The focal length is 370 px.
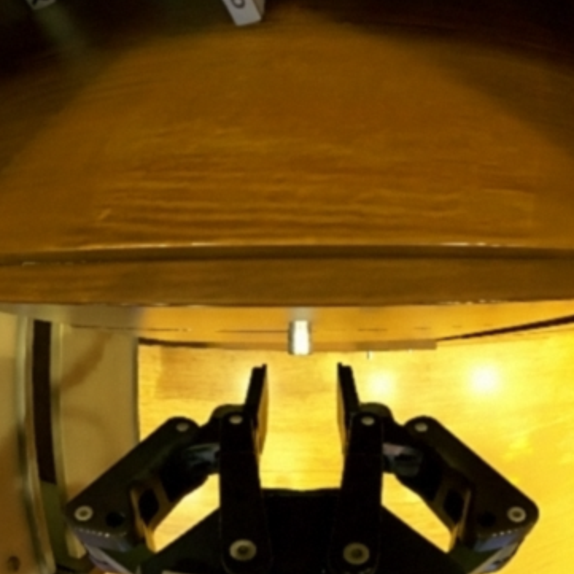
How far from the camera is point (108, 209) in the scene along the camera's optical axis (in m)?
0.116

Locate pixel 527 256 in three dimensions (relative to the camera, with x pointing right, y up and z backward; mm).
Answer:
(88, 11, -118)

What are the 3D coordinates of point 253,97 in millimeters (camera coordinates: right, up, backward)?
(-13, 67, -121)

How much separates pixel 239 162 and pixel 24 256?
93 mm

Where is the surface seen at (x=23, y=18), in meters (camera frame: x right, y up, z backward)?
(-0.162, 0.159, -0.143)

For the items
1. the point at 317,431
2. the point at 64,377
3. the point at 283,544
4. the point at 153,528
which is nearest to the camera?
the point at 283,544

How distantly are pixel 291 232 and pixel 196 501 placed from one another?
1281 millimetres

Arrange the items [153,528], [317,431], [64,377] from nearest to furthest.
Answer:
[153,528] < [64,377] < [317,431]

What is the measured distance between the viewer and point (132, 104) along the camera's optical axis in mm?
124

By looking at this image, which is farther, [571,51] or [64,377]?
[64,377]

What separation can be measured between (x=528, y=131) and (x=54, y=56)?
216 mm

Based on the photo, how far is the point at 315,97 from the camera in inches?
4.71

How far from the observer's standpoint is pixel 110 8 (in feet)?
0.454

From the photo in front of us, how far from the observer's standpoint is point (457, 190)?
111 millimetres

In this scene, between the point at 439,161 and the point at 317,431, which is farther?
the point at 317,431

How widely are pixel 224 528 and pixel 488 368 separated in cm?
128.4

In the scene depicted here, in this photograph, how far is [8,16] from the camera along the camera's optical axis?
131 mm

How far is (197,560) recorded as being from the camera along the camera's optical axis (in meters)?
0.075

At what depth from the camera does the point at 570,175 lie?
11.0cm

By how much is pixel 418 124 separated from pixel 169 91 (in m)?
0.093

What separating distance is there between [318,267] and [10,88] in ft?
0.583

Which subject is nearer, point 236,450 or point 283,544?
point 283,544

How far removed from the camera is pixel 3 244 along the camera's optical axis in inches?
4.61
